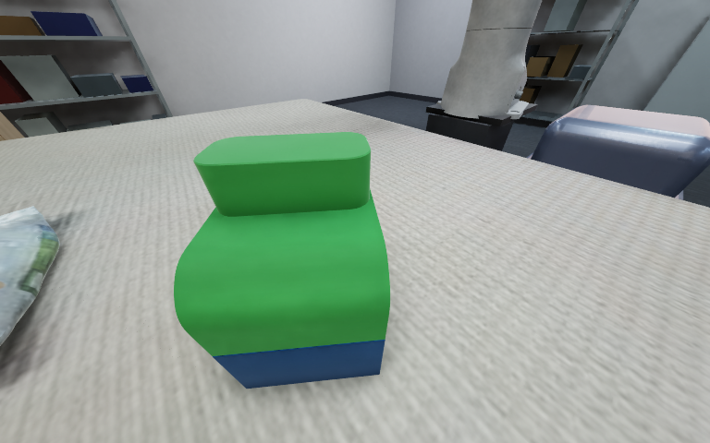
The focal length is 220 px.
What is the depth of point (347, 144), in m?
0.08
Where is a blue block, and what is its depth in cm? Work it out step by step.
Position in the image: (265, 367)
Edges: (228, 372), (382, 357)
Size in pixels = √((382 − 228)² + (372 − 357)²) = 155 px
Physical size ≈ 6.3 cm
Depth = focal length × physical size ÷ size in pixels = 220 × 6.3 ÷ 155 = 8.9 cm
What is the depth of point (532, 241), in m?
0.17
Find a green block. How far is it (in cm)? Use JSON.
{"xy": [275, 269], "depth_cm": 6.5}
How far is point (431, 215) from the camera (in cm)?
20.3
